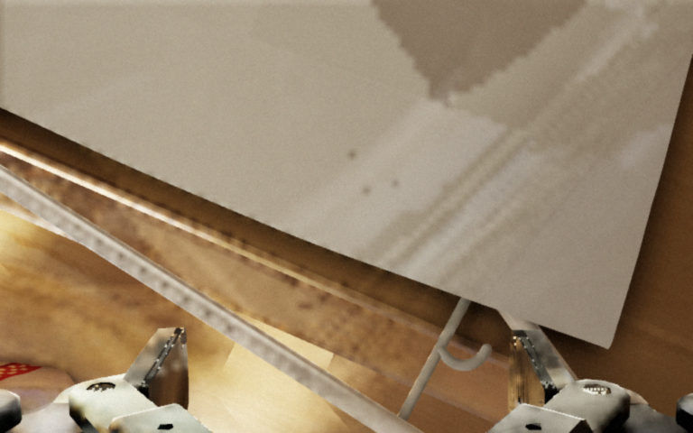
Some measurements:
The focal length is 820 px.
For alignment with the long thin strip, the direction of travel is left.
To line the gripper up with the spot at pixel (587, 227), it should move 7.4 cm right and 2.2 cm up.
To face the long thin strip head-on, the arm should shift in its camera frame up.
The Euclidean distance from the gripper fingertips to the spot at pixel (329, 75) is 10.3 cm.
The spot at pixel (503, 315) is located 6.8 cm from the end effector's fingertips.
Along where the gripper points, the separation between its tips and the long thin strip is 5.4 cm.
